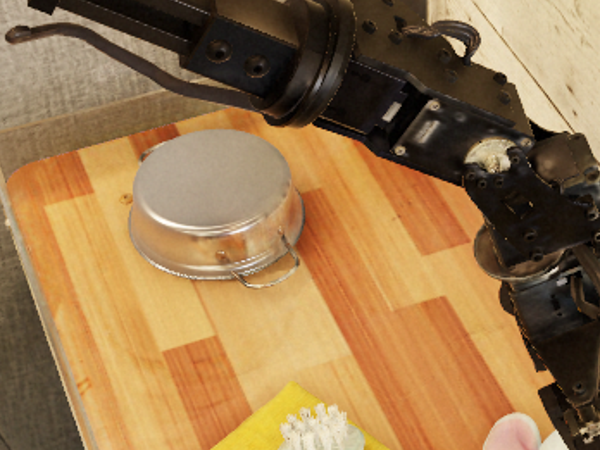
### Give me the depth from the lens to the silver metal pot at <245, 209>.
82.7 cm.

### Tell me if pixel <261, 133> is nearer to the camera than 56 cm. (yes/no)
No.

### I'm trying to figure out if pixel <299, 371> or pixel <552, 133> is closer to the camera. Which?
Pixel <552, 133>.

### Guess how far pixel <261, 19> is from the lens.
52.6 cm.

